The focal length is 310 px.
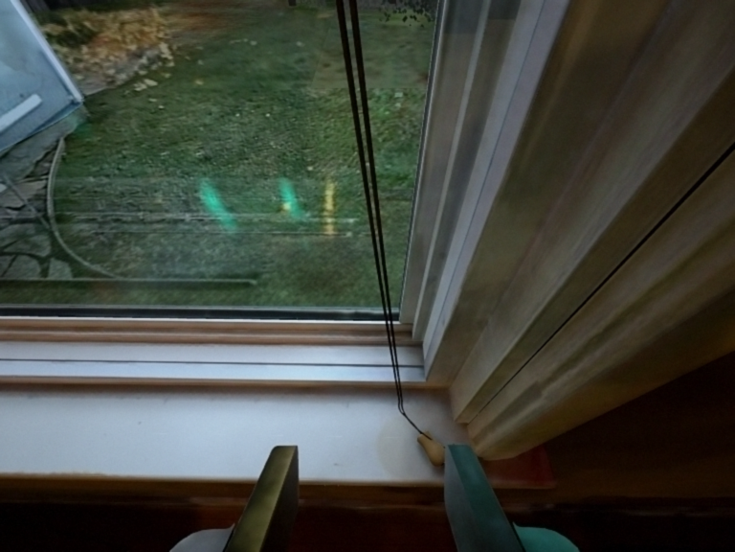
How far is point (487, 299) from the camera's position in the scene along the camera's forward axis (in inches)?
8.61

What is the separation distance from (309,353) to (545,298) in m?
0.267

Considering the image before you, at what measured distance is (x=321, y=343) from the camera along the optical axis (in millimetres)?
368

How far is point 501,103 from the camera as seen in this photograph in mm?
148

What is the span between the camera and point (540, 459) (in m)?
0.312

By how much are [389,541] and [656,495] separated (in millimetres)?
758

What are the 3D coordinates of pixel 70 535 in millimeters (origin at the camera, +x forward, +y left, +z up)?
(1045, 986, -859)

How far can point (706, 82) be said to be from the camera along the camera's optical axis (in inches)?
3.29

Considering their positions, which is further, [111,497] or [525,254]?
[111,497]

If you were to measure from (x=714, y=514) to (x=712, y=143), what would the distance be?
167.3cm

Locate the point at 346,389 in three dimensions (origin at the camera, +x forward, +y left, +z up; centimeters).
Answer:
(35.7, 2.3, -12.8)

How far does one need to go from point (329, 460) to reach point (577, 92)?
0.339 metres

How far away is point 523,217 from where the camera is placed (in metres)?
0.161

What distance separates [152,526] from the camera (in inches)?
41.64

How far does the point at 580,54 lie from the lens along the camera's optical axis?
106mm

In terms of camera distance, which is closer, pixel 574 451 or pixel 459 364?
pixel 459 364

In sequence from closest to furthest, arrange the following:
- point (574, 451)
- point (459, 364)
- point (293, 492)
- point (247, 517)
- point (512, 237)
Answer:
1. point (247, 517)
2. point (293, 492)
3. point (512, 237)
4. point (459, 364)
5. point (574, 451)

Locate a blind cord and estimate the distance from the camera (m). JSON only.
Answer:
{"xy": [434, 455], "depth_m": 0.300}
